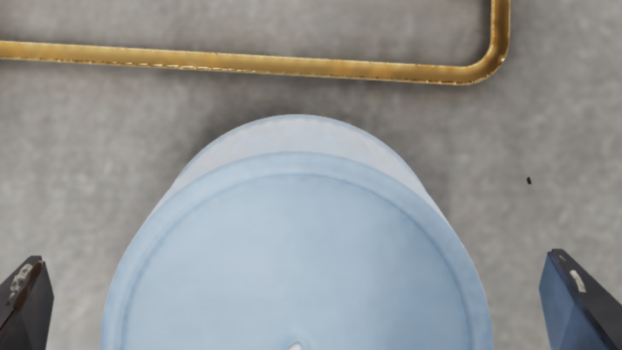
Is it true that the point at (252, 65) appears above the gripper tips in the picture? Yes
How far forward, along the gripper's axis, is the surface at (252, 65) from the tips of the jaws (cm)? Roughly 10.8 cm
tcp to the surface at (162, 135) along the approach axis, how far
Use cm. Roughly 9.8 cm
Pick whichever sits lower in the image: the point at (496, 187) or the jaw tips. The jaw tips
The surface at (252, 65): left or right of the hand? Left
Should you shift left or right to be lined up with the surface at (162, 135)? Left
